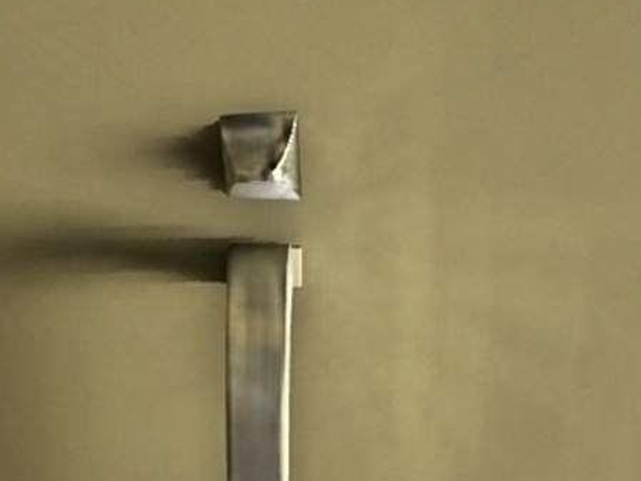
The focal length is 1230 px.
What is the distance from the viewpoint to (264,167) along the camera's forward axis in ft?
0.646

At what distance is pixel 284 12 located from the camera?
193 millimetres

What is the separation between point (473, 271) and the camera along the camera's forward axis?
0.696 feet

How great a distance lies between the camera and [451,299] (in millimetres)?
214

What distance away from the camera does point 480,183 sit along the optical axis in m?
0.205

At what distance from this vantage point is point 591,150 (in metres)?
0.203

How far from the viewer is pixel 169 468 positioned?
22.9 cm

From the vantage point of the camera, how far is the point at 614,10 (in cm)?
19.3

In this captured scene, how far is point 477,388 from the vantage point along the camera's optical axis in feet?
0.727

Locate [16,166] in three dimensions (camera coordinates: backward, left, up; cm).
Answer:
(-20.4, 5.1, 1.2)
